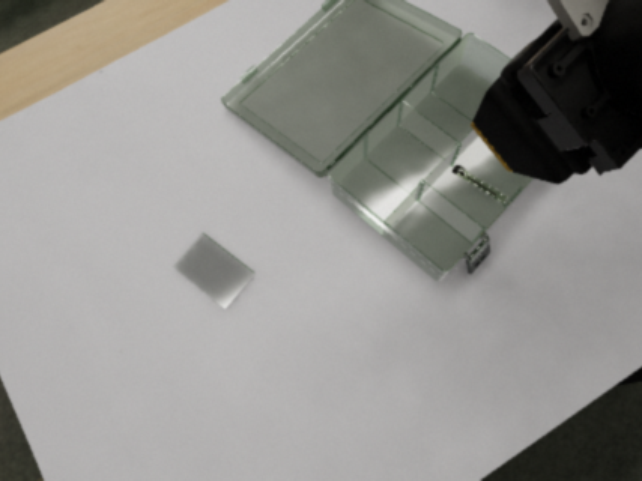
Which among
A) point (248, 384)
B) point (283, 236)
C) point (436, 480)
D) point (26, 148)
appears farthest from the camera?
point (26, 148)

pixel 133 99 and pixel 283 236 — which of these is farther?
pixel 133 99

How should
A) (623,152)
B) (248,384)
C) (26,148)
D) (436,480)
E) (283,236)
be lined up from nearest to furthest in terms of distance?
(623,152) → (436,480) → (248,384) → (283,236) → (26,148)

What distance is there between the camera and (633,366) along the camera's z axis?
0.421 meters

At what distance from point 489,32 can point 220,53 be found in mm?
267

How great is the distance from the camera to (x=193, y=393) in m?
0.431

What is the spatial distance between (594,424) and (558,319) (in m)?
0.711

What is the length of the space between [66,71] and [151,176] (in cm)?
17.7

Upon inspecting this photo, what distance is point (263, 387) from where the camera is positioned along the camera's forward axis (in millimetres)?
430

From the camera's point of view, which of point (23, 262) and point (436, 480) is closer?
point (436, 480)

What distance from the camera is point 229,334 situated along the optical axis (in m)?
0.445

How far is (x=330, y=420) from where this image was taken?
16.50 inches

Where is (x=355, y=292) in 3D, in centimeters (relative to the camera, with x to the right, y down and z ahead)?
(2.9, 4.3, 45.2)

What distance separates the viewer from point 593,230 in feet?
1.508

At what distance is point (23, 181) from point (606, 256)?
1.709ft

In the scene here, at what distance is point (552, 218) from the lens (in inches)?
18.31

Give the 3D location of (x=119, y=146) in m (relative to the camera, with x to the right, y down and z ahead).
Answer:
(-0.189, -0.088, 0.509)

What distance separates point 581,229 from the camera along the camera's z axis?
1.512ft

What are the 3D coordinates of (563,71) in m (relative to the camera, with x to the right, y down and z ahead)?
(0.099, -0.069, 0.220)

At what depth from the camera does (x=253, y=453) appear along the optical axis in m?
0.414

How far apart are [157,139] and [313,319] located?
227mm

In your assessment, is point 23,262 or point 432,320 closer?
point 432,320

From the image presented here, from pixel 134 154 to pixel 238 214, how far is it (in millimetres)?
118
